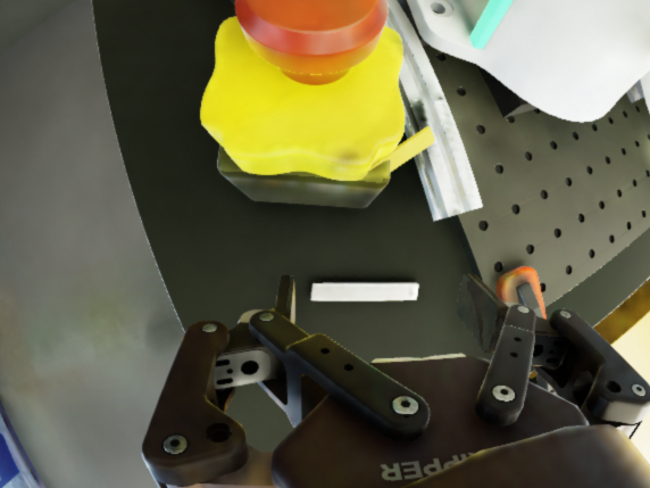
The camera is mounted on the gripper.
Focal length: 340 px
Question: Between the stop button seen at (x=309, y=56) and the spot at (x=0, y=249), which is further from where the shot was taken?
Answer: spot at (x=0, y=249)

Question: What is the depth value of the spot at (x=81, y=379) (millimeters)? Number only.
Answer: 1114

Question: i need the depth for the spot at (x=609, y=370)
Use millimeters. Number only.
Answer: 76

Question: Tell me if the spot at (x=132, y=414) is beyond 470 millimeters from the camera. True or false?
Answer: True

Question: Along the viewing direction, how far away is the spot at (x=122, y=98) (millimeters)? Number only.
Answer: 182

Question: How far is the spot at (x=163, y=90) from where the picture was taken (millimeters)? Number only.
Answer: 184

